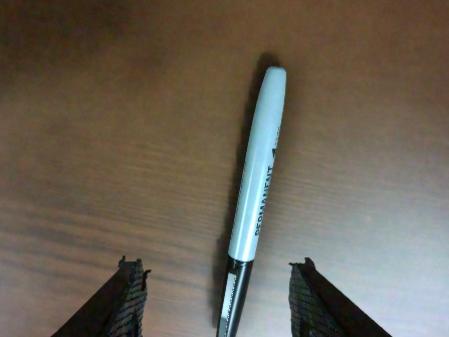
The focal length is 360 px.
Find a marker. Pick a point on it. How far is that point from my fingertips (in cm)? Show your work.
Where the fingertips would meet: at (218, 282), depth ≈ 9.5 cm
Marker: at (268, 107), depth ≈ 15.0 cm
Ahead = object depth - fingertip depth = 15.0 - 9.5 = 5.5 cm
Right of the fingertips ≈ 2.4 cm
Down from the fingertips ≈ -5.7 cm
Total distance = sqrt(ahead^2 + right^2 + down^2) = sqrt(5.5^2 + 2.4^2 + (-5.7)^2) = 8.3 cm
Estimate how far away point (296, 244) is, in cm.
17.7
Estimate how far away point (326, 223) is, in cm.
17.3
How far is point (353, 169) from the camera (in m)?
0.166
